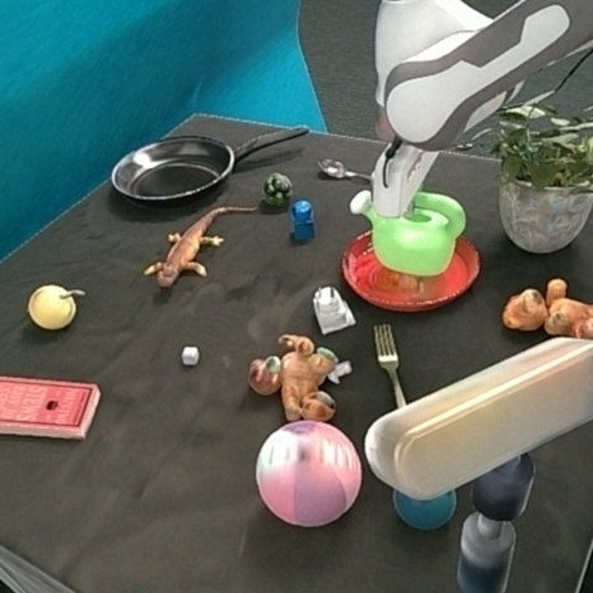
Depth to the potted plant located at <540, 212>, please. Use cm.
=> 102.4 centimetres
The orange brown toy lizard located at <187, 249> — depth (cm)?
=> 115.4 centimetres
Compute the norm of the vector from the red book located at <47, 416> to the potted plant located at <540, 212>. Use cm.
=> 72.2 centimetres
